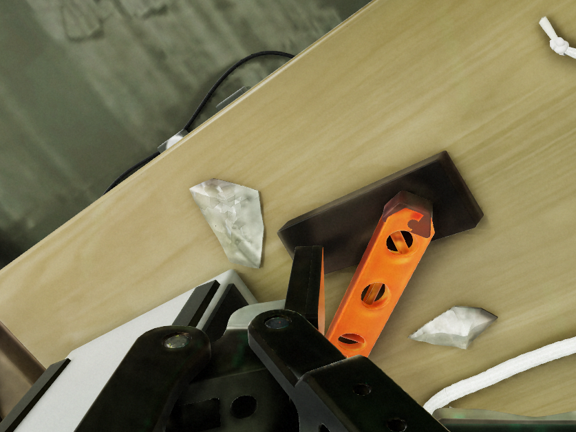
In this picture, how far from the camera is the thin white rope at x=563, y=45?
~41.3 cm
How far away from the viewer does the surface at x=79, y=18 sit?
~126.5 cm
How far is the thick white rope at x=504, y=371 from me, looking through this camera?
~53.8 cm
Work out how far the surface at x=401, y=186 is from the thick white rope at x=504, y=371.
~19.8 cm
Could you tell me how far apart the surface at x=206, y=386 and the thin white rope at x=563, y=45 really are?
~39.1 cm
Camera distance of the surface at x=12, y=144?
~143.3 cm
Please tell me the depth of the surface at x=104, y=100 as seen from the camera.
~133.3 cm
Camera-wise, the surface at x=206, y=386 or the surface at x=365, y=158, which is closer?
The surface at x=206, y=386
